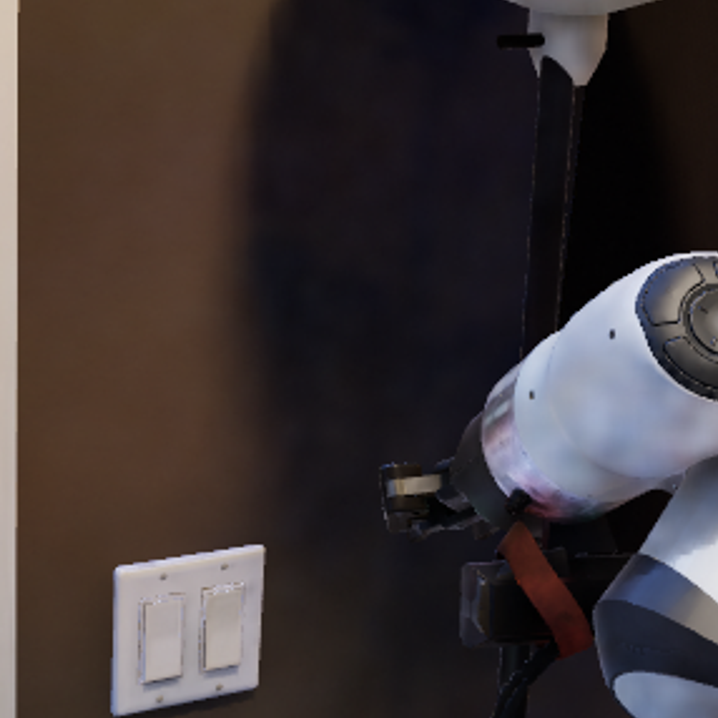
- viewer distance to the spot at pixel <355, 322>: 121.5 cm.
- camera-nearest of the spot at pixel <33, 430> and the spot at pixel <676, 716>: The spot at pixel <676, 716>.
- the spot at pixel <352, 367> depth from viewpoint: 122.6 cm.
